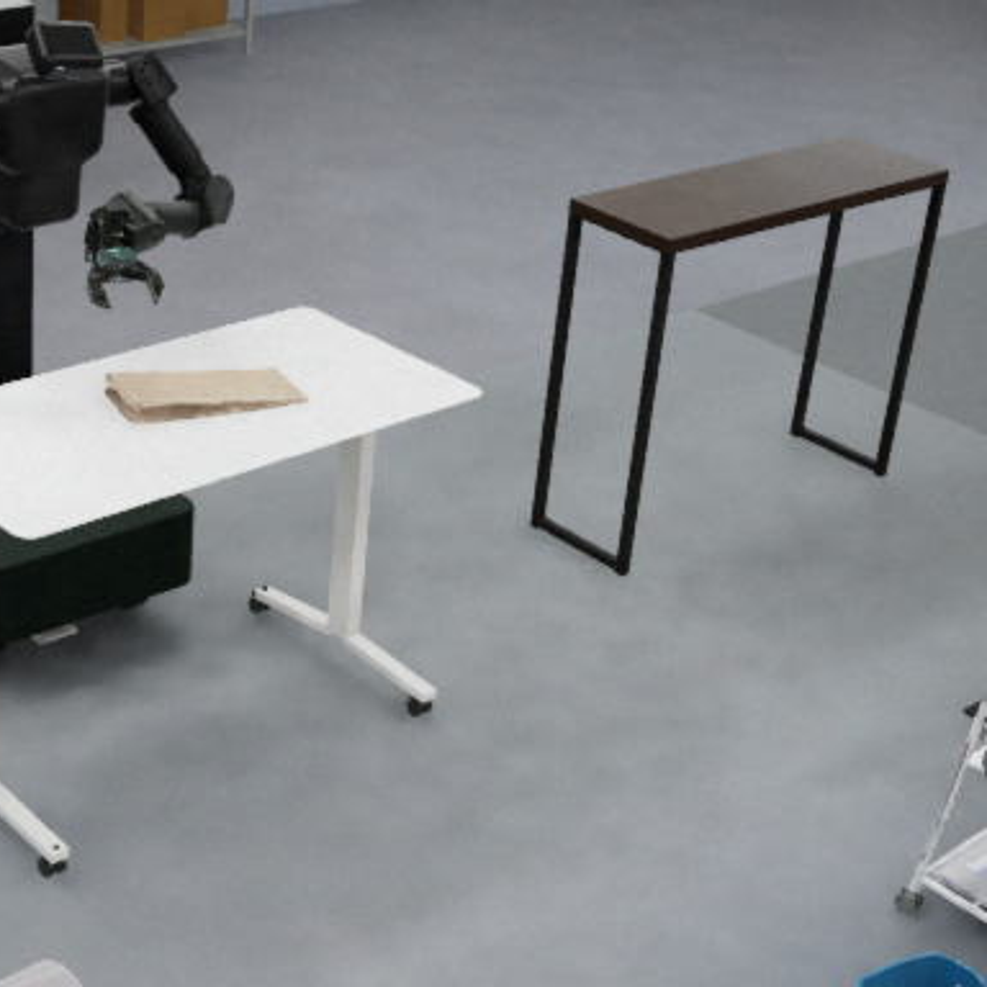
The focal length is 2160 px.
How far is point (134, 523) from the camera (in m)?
4.991
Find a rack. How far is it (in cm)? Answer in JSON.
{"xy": [949, 864], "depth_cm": 442.0}
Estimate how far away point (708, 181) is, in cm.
561.2
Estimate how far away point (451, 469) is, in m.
6.095
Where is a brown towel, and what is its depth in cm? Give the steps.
Position in the image: (217, 386)
Edge pixels: (108, 398), (302, 393)
Span in the image = √((302 - 108)² + (398 - 393)²) = 194 px
Actual span ≈ 40.4 cm
Distance = focal length · actual span / span in the image = 2160 · 40.4 / 194 = 449.8 cm
